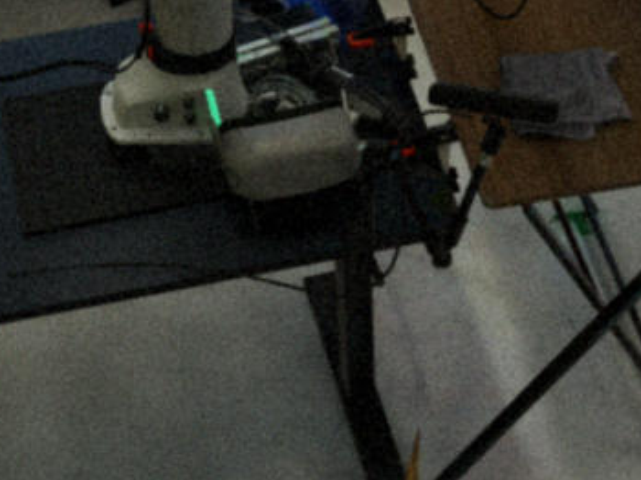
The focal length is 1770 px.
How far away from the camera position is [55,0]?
420.6 centimetres

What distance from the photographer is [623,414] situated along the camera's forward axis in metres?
3.30

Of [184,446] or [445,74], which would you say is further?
[184,446]

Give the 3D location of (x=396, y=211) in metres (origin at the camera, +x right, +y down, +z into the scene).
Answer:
(0.113, -0.042, 2.634)

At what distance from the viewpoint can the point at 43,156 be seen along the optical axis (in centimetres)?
272.8

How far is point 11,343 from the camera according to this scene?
3468 millimetres

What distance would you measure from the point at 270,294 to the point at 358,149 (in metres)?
1.03

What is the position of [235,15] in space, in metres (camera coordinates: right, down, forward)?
(-0.141, -0.372, 2.963)

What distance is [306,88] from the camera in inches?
109.29

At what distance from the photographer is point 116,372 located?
3407mm

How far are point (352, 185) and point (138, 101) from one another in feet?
1.13

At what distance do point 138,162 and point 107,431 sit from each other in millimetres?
774

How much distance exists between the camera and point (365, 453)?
10.491 ft

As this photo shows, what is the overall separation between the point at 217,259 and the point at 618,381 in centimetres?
107.5

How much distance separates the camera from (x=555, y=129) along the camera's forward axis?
2.79 m

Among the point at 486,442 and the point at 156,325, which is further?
the point at 156,325

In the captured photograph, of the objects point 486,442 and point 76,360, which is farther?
point 76,360

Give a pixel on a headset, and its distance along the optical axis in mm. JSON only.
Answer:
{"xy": [275, 167], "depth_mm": 2499}
